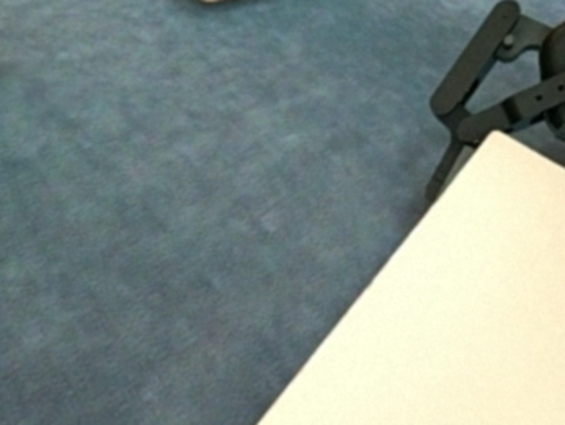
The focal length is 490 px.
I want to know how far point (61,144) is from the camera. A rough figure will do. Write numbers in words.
thirty centimetres
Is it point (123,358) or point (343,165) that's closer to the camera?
point (123,358)
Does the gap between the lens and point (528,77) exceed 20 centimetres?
yes
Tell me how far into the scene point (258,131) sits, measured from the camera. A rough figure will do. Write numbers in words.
thirty-three centimetres
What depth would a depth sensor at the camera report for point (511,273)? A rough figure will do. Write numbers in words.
eighteen centimetres
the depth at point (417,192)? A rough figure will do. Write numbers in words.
thirty centimetres
